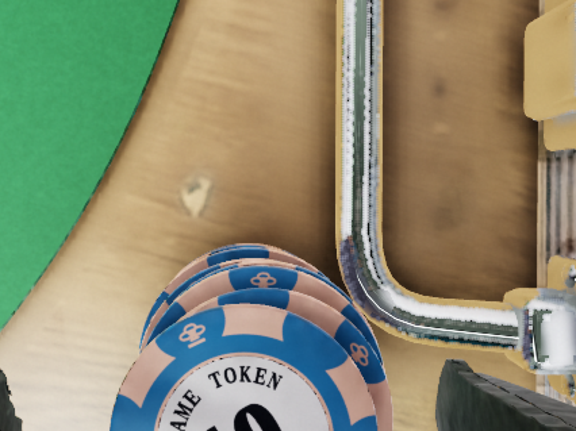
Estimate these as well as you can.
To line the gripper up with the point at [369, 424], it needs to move 2.0 centimetres to the right.
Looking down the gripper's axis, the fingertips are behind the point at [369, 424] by 0.7 centimetres.
